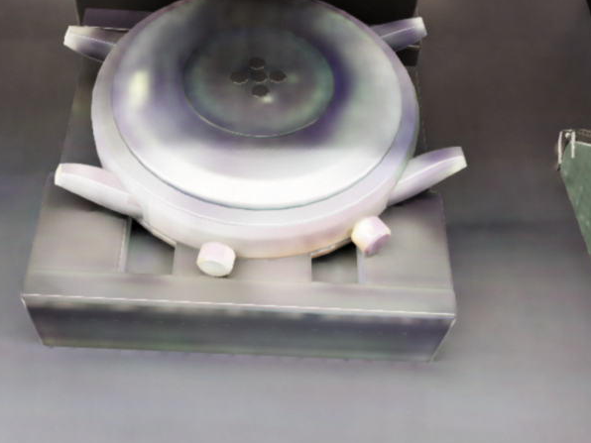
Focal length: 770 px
Query: How far is pixel (564,217) from me, looking through this camera?
[1] 13.8 cm
[2] 6.6 cm
Result: [1]
Query: What depth would a depth sensor at the camera report for pixel (2,147)?
[1] 7.9 cm
[2] 23.2 cm
[3] 13.6 cm
Result: [3]
Query: Could you estimate how far pixel (136,438) is from the camera?
[1] 5.1 cm
[2] 23.4 cm
[3] 10.9 cm
Result: [3]
Query: what is distance of pixel (24,249) to the camera
[1] 12.5 cm
[2] 4.6 cm
[3] 2.7 cm
[4] 7.5 cm
Result: [1]
Query: Find the distance between pixel (4,237) and the camera.
[1] 26.5 cm
[2] 56.0 cm
[3] 12.6 cm
[4] 118.4 cm
Result: [3]
Query: Where along the depth axis is pixel (494,224), counting from the camera?
[1] 7.6 cm
[2] 13.6 cm
Result: [2]
